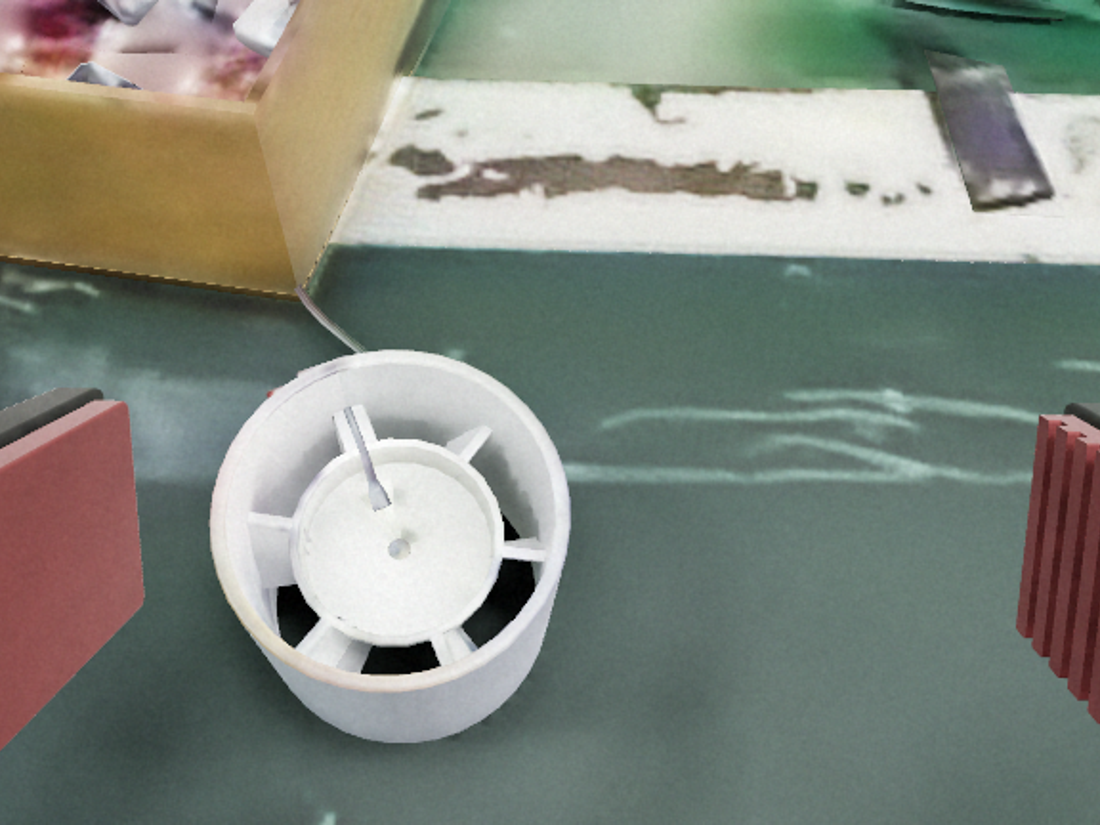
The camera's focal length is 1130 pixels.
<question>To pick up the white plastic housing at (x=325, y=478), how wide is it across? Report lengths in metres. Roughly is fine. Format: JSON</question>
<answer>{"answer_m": 0.06}</answer>
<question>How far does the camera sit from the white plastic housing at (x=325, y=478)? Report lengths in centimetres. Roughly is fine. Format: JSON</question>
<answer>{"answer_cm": 19}</answer>
